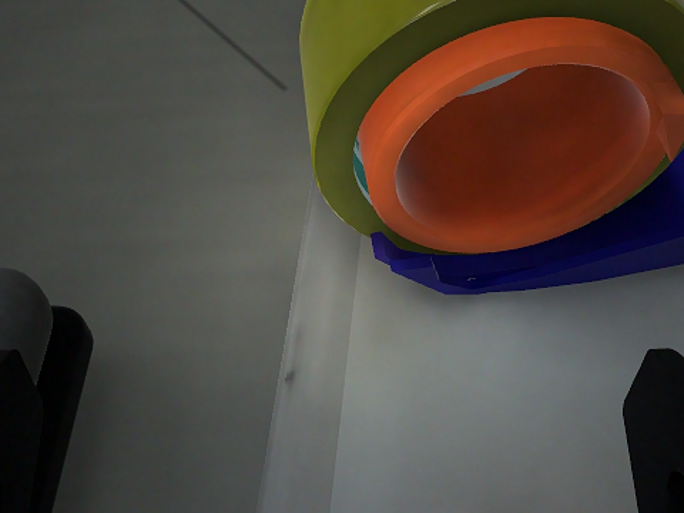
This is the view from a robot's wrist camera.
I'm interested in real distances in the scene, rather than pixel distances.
The distance separating the spot at (478, 232) and the spot at (452, 208) is roughly 0.4 inches.
In terms of distance to the camera, between the spot at (643, 405) and the spot at (433, 81) the larger belongs to the spot at (433, 81).
Looking through the camera, the spot at (472, 13) is about 6.0 inches away.
